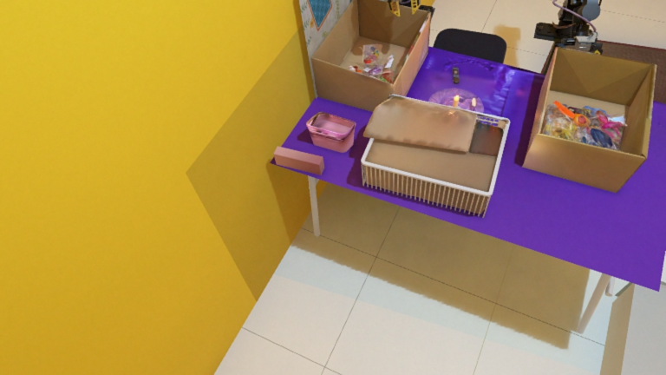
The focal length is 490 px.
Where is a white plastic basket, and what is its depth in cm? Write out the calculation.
Position in the image: (462, 163)
Edge pixels: (363, 135), (498, 168)
Apparent size = sqrt((498 - 363)**2 + (168 - 135)**2) = 139 px
True size ~ 41.9 cm
Distance from the camera = focal length * true size / apparent size = 490 * 41.9 / 139 = 147.7 cm
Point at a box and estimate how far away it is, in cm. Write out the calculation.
Position in the image: (286, 155)
Edge pixels: (273, 154), (324, 166)
Apparent size = sqrt((324 - 273)**2 + (166 - 154)**2) = 52 px
True size ~ 17.5 cm
Distance from the camera = focal length * true size / apparent size = 490 * 17.5 / 52 = 164.9 cm
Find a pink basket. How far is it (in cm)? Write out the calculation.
Position in the image: (322, 134)
Edge pixels: (306, 124), (353, 138)
Apparent size = sqrt((353 - 306)**2 + (138 - 124)**2) = 49 px
True size ~ 16.6 cm
Distance from the camera = focal length * true size / apparent size = 490 * 16.6 / 49 = 166.0 cm
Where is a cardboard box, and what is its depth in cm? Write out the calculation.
Position in the image: (622, 88)
Edge pixels: (579, 182), (610, 56)
Apparent size = sqrt((610 - 579)**2 + (182 - 56)**2) = 130 px
True size ~ 43.6 cm
Distance from the camera = focal length * true size / apparent size = 490 * 43.6 / 130 = 164.3 cm
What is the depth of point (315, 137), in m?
1.68
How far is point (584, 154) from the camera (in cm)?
143.7
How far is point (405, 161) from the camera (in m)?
1.50
